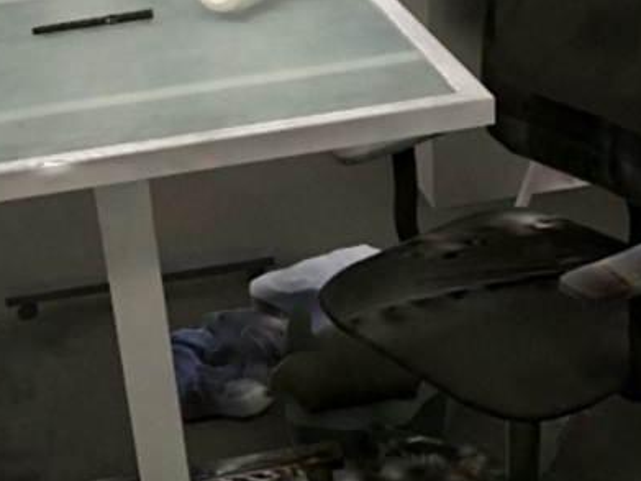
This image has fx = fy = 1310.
### Please identify which of the mesh chair seen at (577, 40) and the surface at (610, 301) is nearest the camera. Answer in a sentence.
It's the surface at (610, 301).

### Hey, which is nearer the camera, the surface at (625, 289) or the surface at (74, 283)? Answer in a sentence.
That would be the surface at (625, 289).

### Tell me if the surface at (497, 79) is farther away than the surface at (445, 421).
no

### The surface at (256, 309) closer than 4 feet to the lens?
no

### Please estimate how far the mesh chair seen at (577, 40) lies from the surface at (625, 289). Tell me briefly.
Looks like 1.6 feet.

### Tell me how far into the scene the surface at (412, 9) sits, measured from the camera. Tell me briefly.
Looks like 10.7 feet.

### I'd like to know the distance between the surface at (445, 421) and the surface at (610, 301). Tell me briefly.
About 3.0 feet, straight-line.

### Estimate the real-world distance between the surface at (256, 309) and the surface at (497, 79). Tell me briefly.
approx 3.1 feet

